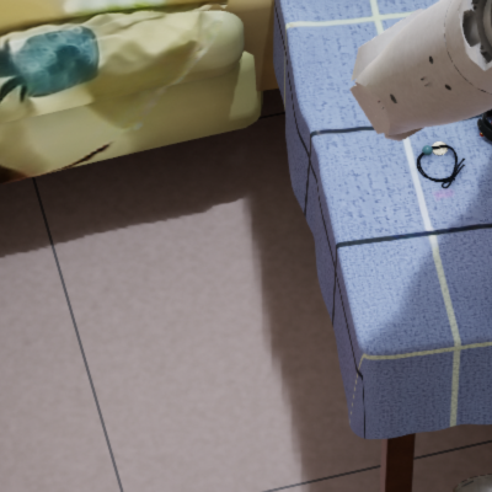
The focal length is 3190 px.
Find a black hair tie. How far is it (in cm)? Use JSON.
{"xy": [442, 149], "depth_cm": 376.1}
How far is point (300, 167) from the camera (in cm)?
386.0
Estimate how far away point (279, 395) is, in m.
4.128
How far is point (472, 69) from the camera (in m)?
2.911
